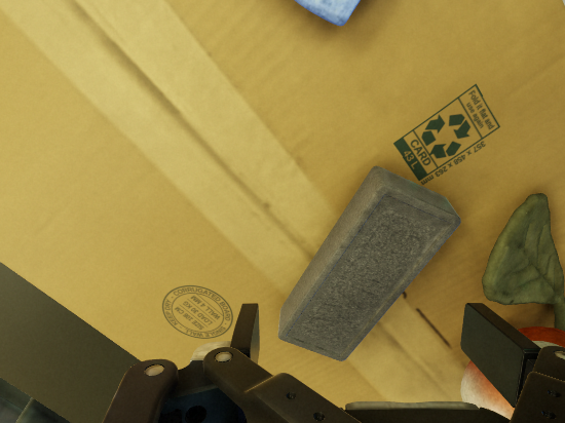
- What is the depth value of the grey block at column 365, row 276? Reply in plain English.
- About 0.217m from the camera.
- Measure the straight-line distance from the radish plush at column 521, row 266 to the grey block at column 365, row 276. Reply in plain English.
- That's roughly 0.092m.
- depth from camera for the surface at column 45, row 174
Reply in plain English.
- Roughly 0.230m.
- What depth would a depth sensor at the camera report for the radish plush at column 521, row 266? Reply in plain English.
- Approximately 0.217m.
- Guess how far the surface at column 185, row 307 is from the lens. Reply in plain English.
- It's roughly 0.274m from the lens.
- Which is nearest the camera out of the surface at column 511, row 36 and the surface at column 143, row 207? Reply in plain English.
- The surface at column 511, row 36 is closer.
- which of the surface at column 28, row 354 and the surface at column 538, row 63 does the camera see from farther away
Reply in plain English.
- The more distant is the surface at column 28, row 354.
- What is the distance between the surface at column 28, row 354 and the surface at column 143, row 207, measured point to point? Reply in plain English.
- Around 0.671m, point to point.
